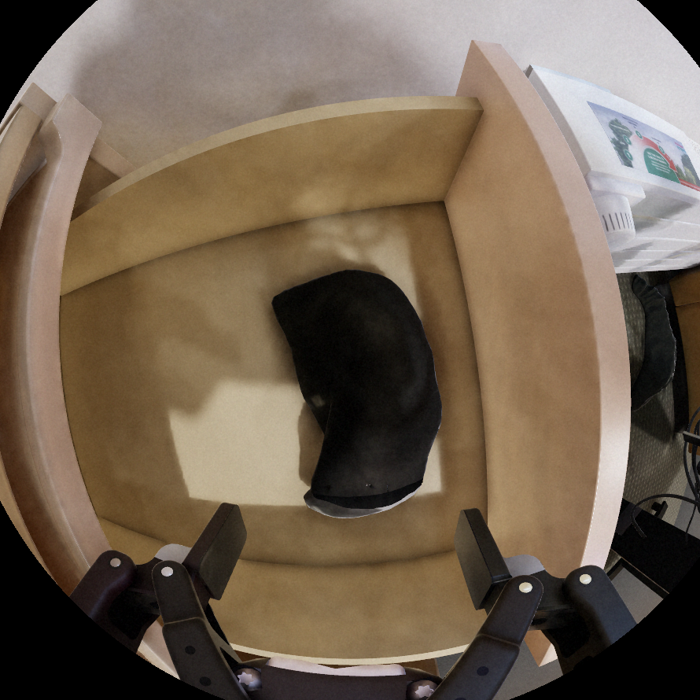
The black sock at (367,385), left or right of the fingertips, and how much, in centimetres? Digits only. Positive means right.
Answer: 0.7
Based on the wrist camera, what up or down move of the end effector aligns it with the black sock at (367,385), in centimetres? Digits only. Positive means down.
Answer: -4.1
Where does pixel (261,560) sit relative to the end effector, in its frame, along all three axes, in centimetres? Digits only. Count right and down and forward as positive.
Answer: -9.4, 15.8, 7.7
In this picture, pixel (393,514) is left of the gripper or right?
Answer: right
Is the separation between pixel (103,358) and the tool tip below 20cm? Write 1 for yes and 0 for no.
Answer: 0
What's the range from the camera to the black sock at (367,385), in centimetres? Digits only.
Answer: 15.6
